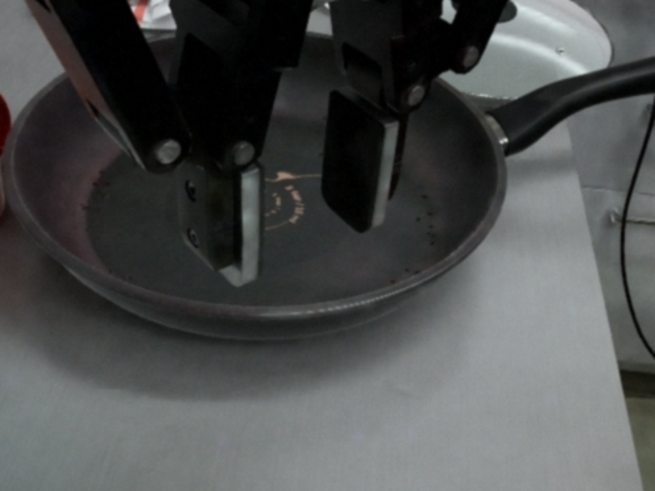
pixel (386, 40) distance from viewpoint ... 202 millimetres.
depth offset pixel (414, 212) relative to pixel (314, 381) ... 111 millimetres.
estimated 3D distance, pixel (233, 223) to pixel (386, 40) ... 56 millimetres.
sensor-to-pixel (185, 29) distance ... 189 millimetres.
pixel (314, 381) to pixel (414, 212) dist ... 162 millimetres.
which farther pixel (315, 437) or pixel (401, 103) ... Pixel (315, 437).
distance from camera to pixel (233, 223) ... 210 millimetres.
